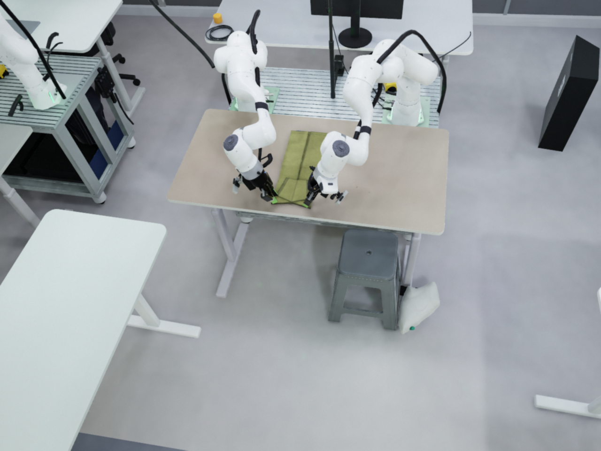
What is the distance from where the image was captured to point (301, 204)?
2.11 metres

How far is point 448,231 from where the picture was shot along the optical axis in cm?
305.2

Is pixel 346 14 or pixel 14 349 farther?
pixel 346 14

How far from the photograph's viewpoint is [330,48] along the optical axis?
2.41 meters

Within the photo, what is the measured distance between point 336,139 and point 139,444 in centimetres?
178.4

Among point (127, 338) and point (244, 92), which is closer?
point (244, 92)

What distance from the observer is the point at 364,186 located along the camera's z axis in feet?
7.08

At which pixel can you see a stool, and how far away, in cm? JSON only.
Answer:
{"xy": [377, 263], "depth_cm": 242.8}

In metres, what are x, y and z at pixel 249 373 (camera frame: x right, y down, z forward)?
(-0.268, 0.778, 2.625)

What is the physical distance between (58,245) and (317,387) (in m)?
1.41

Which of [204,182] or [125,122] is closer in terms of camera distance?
[204,182]

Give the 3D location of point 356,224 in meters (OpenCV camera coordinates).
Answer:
(0.230, -0.003, 2.059)

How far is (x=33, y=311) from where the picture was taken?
1.93m

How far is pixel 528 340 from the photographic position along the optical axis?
261.8cm

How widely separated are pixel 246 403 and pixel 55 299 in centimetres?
108.9

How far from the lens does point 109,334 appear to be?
184.5cm

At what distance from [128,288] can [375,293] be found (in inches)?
55.98

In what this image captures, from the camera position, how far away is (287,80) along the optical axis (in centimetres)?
284.3
